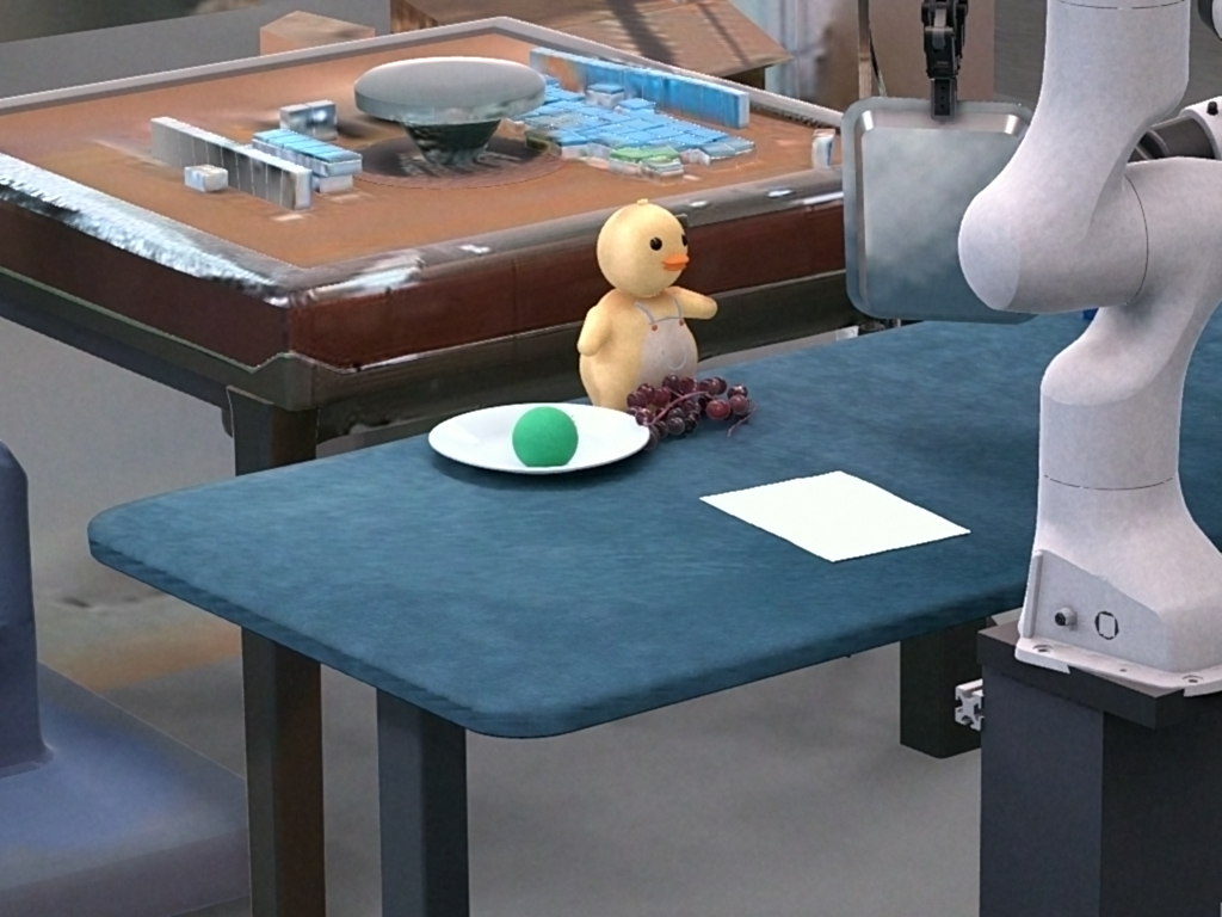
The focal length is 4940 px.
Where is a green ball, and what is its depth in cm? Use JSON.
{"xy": [536, 448], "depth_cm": 444.3}
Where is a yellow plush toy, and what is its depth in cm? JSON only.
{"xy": [619, 362], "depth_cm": 461.3}
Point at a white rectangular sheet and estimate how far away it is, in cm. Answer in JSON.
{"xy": [849, 506], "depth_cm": 437.1}
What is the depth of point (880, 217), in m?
4.494
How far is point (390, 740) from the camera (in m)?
4.265
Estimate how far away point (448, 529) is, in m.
4.328
